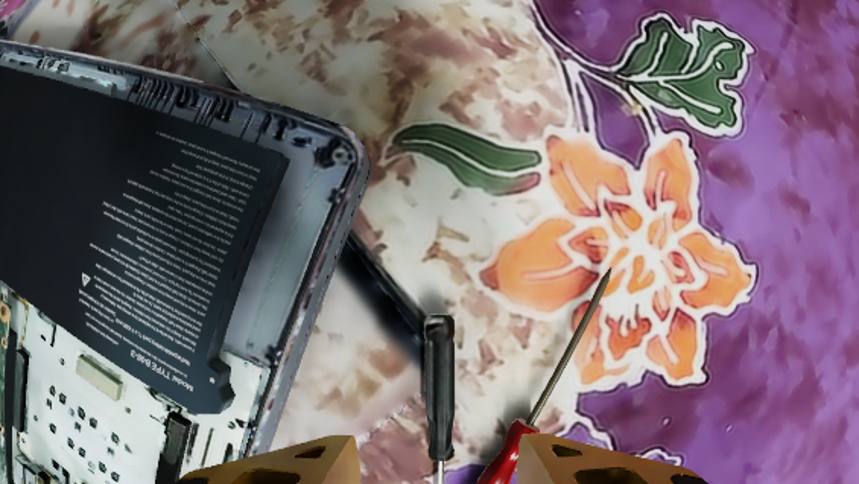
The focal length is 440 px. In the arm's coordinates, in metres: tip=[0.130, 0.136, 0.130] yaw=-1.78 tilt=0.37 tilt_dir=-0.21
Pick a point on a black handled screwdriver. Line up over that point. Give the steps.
Black handled screwdriver: at (440, 346)
Spot straight below the gripper: (436, 392)
Error right in the picture ~ 0.002 m
Error up in the picture ~ 0.015 m
Picture right, in the arm's axes = (cos(yaw), sin(yaw)) = (cos(-1.78), sin(-1.78)) = (-0.208, -0.978)
Picture up, in the arm's axes = (-sin(yaw), cos(yaw)) = (0.978, -0.208)
Move = error right * picture right + error up * picture up = 0.002 * (-0.208, -0.978) + 0.015 * (0.978, -0.208) = (0.014, -0.005) m
Target = tip + move = (0.130, 0.136) + (0.014, -0.005) = (0.144, 0.131) m
Distance to move = sqrt(0.014**2 + (-0.005)**2) = 0.015 m
Lined up before moving (within 0.02 m)? 0.015 < 0.02, so yes
